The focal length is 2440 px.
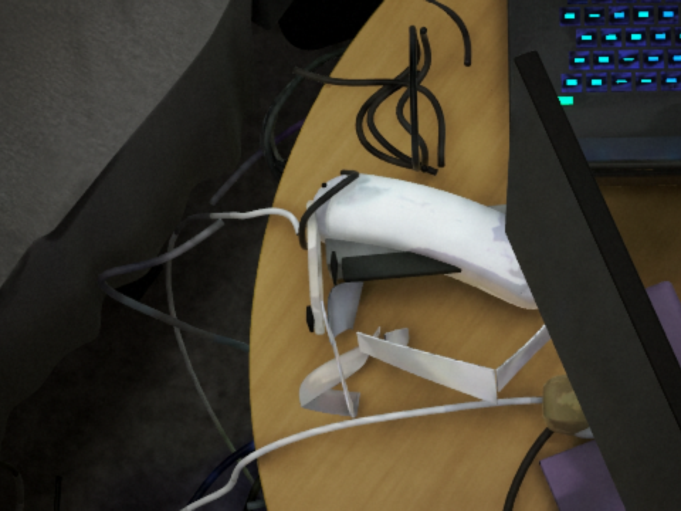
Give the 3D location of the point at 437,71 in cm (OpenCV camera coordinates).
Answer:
(7.4, -14.0, 185.6)

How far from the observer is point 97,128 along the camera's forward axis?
186.3 cm

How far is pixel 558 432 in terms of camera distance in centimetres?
172.3

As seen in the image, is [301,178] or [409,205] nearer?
[409,205]

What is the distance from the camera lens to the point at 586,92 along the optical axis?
1.817 m

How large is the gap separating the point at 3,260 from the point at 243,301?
764 millimetres

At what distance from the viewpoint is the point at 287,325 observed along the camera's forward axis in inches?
70.38

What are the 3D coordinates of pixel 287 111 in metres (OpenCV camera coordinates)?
(-0.058, -0.157, 2.654)

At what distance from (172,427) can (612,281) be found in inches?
50.97

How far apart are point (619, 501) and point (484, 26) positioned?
15.42 inches

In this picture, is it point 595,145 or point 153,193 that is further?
point 153,193

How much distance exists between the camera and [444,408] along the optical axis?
5.625ft

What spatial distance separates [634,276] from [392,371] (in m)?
0.508

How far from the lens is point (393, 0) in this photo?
6.170 feet

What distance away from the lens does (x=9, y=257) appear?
1.829 m

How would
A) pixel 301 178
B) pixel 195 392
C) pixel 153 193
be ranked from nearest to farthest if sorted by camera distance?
1. pixel 301 178
2. pixel 153 193
3. pixel 195 392

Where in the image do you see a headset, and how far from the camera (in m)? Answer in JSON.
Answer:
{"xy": [379, 234], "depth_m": 1.726}

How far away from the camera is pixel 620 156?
1.582 meters

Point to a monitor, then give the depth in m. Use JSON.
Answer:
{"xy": [644, 454], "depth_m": 1.371}
